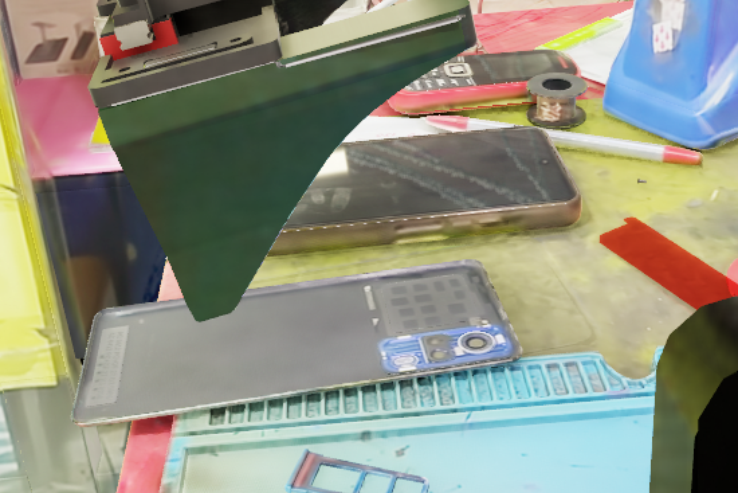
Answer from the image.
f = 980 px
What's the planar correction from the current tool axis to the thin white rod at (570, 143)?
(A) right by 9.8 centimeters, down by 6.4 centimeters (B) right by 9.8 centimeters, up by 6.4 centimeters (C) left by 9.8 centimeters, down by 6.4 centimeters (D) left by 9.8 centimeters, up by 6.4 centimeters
A
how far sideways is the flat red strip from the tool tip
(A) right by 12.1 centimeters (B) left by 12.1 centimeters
A
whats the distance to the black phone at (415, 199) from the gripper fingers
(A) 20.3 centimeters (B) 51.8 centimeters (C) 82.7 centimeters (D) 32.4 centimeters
D
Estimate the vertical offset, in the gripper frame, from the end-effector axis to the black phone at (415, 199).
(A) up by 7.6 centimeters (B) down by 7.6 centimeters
B
